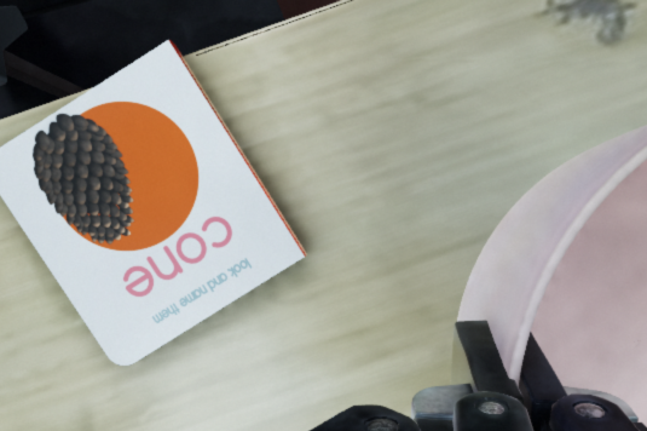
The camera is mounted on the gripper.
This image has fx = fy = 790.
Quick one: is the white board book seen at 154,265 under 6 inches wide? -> yes
